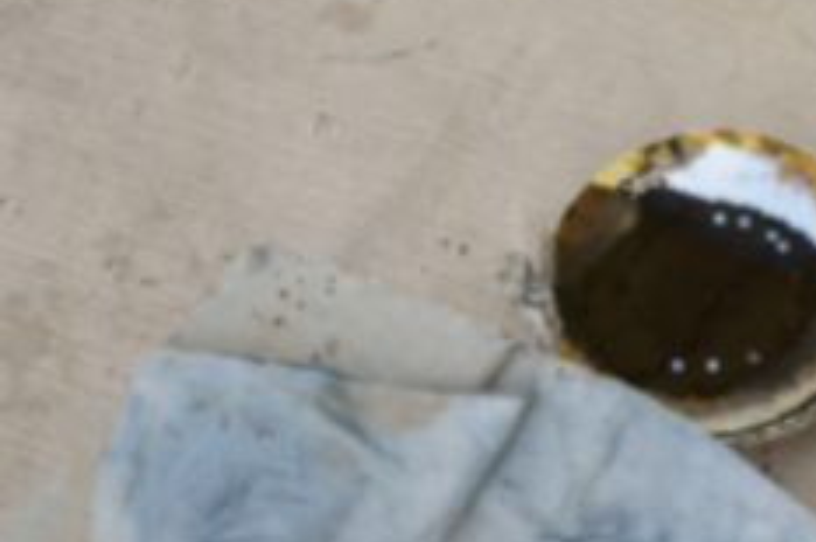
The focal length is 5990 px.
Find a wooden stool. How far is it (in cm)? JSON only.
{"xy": [299, 316], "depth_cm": 332.5}
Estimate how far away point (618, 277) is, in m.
3.64
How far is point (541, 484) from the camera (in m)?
3.27
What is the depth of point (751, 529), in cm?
326.2
